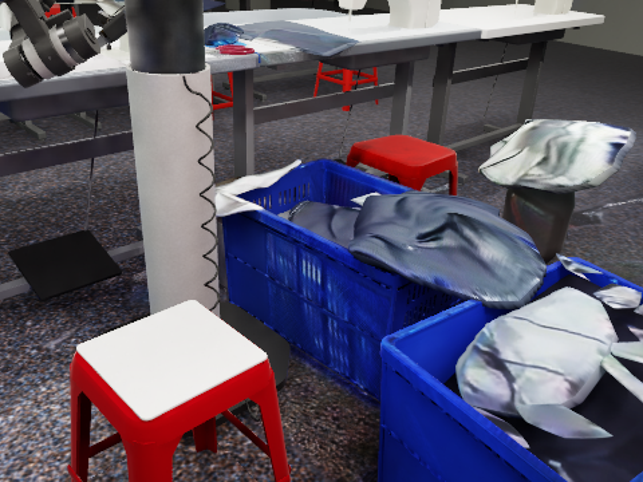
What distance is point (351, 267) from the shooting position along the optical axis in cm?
154.9

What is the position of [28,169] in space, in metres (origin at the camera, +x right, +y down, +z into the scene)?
(-0.855, -0.209, 1.824)

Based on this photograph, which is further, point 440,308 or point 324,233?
point 324,233

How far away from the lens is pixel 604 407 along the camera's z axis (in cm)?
119.4

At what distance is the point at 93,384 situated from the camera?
1.01 metres

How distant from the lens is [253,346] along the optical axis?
3.571 feet

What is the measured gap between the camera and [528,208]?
2.21 metres

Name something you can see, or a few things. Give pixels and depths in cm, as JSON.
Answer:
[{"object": "red stool", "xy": [403, 159], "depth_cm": 199.4}, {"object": "dark grey garment", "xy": [399, 240], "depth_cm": 145.2}, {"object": "white cloth", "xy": [224, 192], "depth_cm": 182.0}]

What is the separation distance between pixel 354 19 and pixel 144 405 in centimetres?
216.2

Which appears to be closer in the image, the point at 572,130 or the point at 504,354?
the point at 504,354

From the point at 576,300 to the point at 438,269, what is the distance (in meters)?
0.31

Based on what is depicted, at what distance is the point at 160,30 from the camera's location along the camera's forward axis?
1250 mm

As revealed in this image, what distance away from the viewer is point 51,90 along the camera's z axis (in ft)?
4.87

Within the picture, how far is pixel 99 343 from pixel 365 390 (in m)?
0.81

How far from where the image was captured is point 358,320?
1.60m

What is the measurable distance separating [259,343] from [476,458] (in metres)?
0.85

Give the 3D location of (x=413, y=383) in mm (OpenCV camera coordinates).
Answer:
(171, 266, 1144)

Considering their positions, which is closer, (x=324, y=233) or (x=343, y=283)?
(x=343, y=283)
